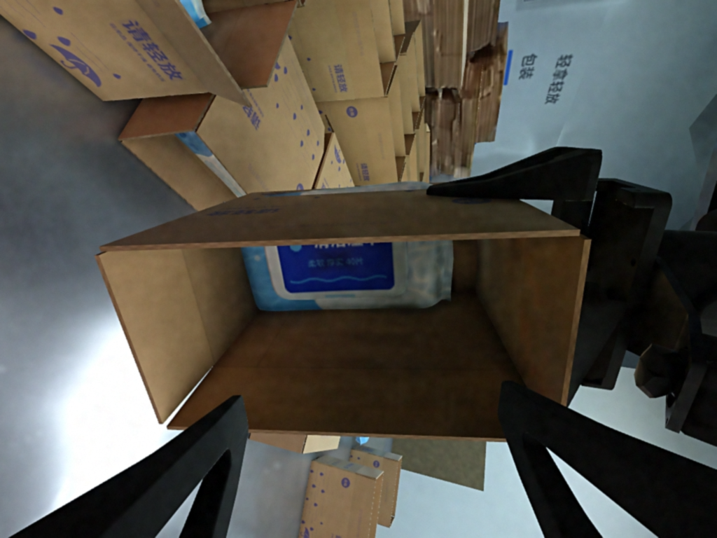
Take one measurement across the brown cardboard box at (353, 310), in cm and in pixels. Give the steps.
Real span ≈ 18.2 cm
Endpoints: (112, 302), (578, 319)
Apparent span = √((578 - 112)² + (319 - 302)²) = 466 px
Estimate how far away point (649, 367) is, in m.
0.108
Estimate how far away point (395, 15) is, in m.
0.560
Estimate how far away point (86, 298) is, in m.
0.264
